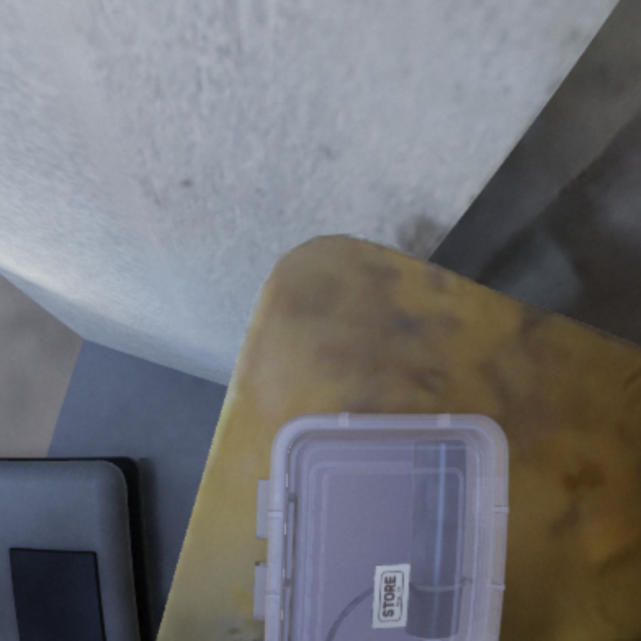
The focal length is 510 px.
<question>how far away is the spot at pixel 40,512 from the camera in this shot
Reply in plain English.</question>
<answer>Around 0.64 m.</answer>
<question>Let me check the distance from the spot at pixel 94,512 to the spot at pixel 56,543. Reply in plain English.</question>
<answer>Around 0.08 m, point to point.</answer>
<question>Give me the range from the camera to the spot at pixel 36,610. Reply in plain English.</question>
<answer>Around 0.59 m.</answer>
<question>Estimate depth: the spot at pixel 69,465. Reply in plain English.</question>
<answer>Roughly 0.68 m from the viewpoint.</answer>
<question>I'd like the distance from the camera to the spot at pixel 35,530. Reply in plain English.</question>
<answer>That's 0.63 m.</answer>
